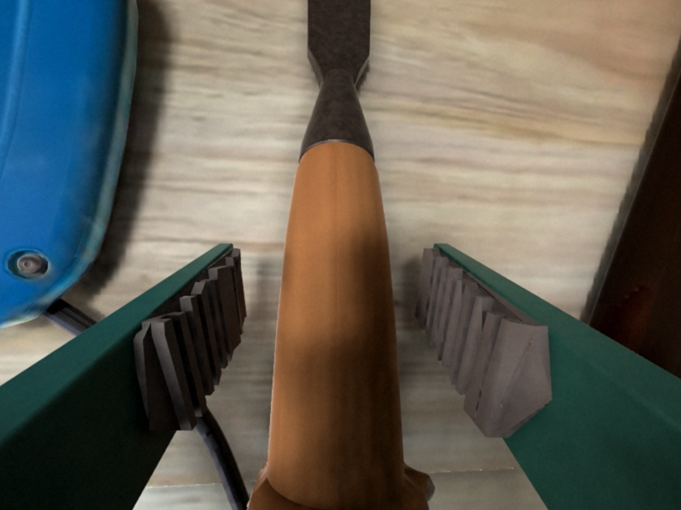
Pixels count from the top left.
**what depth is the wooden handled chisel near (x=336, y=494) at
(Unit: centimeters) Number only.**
6

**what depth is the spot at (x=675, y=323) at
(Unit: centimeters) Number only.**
10

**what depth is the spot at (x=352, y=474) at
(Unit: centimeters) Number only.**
6

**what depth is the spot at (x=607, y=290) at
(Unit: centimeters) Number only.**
12

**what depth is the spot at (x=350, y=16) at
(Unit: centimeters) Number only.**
12

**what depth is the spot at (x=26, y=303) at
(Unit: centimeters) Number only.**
7

